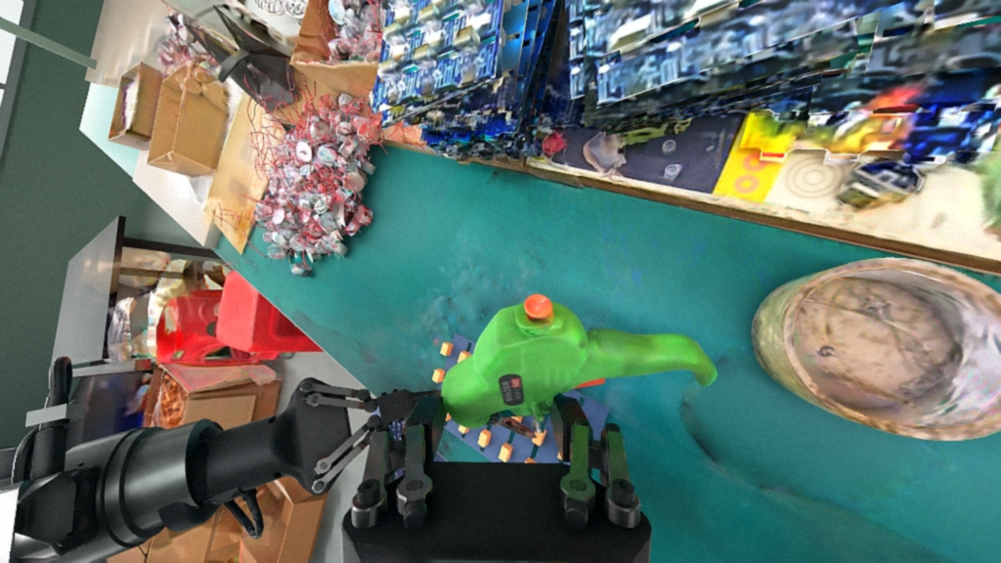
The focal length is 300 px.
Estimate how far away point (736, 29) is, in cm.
11.5
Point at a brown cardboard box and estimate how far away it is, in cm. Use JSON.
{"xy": [195, 120], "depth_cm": 58.5}
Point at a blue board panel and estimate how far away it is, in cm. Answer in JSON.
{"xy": [437, 79], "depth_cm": 17.3}
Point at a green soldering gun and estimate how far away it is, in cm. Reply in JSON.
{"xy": [517, 384], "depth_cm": 15.2}
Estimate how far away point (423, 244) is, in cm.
35.5
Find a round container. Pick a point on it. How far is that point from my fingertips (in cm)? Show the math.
Where the fingertips would meet: pixel (498, 389), depth ≈ 20.6 cm
Round container: pixel (899, 363), depth ≈ 16.5 cm
Forward = object depth - fingertip depth = 16.5 - 20.6 = -4.1 cm
Right of the fingertips ≈ 22.4 cm
Down from the fingertips ≈ -2.9 cm
Straight-line distance = √(forward² + right² + down²) = √((-4.1)² + 22.4² + (-2.9)²) = 23.0 cm
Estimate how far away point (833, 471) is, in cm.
17.7
